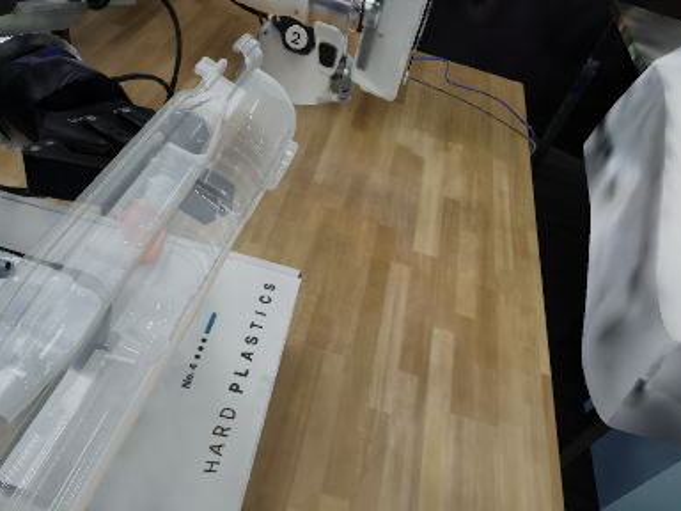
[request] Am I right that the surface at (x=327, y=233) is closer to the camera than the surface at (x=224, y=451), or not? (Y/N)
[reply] N
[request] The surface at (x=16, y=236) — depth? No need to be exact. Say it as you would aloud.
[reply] forty-seven centimetres
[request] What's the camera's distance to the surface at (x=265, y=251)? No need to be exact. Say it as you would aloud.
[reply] sixty-eight centimetres
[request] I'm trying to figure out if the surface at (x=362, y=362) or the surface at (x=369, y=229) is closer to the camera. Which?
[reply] the surface at (x=362, y=362)
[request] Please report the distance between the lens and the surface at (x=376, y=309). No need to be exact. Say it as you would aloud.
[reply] sixty-five centimetres
